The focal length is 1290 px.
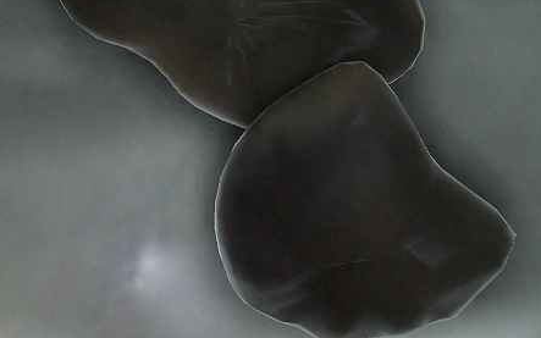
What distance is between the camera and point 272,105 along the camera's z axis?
15.4 cm

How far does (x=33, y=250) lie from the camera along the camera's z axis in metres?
0.175

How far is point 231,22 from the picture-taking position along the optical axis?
0.151 metres

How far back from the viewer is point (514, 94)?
0.551ft

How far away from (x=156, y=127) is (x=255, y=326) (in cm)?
3.2

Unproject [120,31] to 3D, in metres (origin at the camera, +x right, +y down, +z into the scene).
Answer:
(-0.018, -0.016, 0.152)

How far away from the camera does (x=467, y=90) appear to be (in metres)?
0.168

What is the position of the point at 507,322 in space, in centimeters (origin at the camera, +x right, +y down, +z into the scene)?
(3.3, 2.1, 17.9)

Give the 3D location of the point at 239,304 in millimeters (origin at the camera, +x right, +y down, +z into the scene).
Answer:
(-4, 19, 177)

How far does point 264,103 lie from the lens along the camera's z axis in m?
0.157

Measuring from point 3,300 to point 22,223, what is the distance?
12 millimetres

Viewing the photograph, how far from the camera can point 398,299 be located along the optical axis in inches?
6.37

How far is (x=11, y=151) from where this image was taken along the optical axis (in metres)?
0.170

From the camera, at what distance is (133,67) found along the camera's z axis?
0.166 metres
